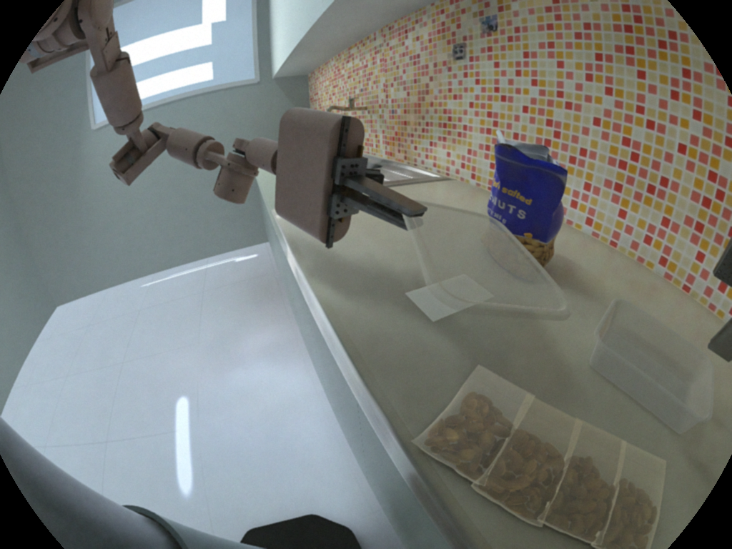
1. what depth is the point at x=322, y=189 at
Give it in inches. No need to be exact. Leave out the unit.
11
2. What's the distance to the clear plastic container lid seen at x=463, y=291 from the camera position (inches)? No need to be exact. Leave out the unit.
6
3. How distant is the point at x=252, y=175 from the clear plastic container lid seen at x=463, y=291 (inches)? No need to be exact. Leave out the unit.
15
